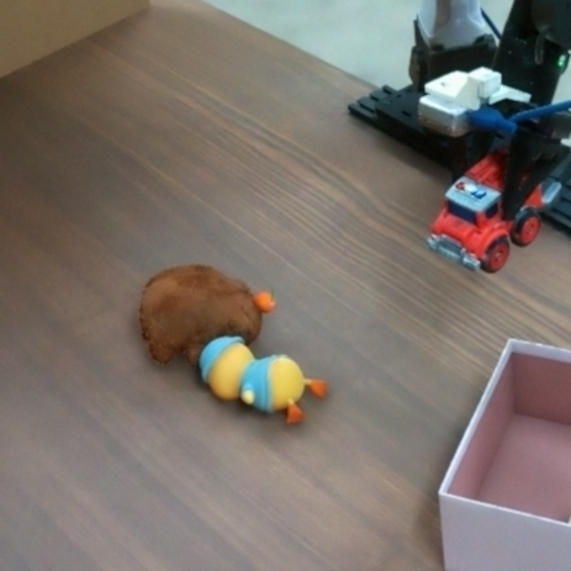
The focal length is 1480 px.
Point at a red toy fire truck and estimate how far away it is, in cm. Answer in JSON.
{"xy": [475, 221], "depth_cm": 122.1}
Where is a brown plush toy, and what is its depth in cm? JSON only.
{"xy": [170, 311], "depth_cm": 140.1}
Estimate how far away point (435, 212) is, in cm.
161.0
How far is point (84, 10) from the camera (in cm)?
196.0
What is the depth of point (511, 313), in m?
1.467
